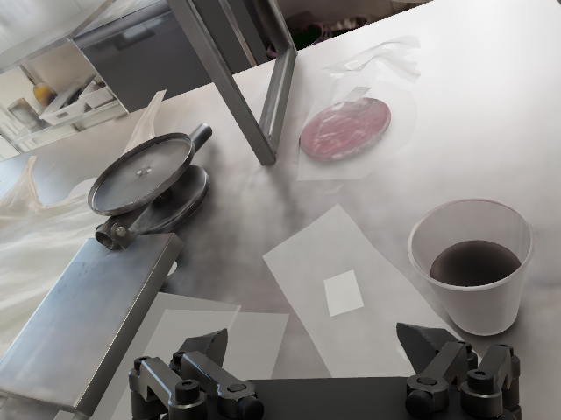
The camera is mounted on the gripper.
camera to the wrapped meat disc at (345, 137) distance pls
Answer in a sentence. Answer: The depth is 0.524 meters.
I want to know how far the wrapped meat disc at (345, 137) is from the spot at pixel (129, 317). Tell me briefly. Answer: Just about 0.317 meters.
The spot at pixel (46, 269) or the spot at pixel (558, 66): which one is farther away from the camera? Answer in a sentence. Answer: That would be the spot at pixel (46, 269).
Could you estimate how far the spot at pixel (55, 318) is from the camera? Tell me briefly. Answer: Depth: 0.485 meters.
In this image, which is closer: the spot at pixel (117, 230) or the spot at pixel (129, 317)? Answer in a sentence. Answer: It looks like the spot at pixel (129, 317) is nearer.
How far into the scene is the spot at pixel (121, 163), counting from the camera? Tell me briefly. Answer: About 0.629 meters.
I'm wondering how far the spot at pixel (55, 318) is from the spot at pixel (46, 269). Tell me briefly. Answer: Roughly 0.170 meters in a straight line.
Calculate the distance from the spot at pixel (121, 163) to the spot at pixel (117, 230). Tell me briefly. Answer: Best guess: 0.158 meters.
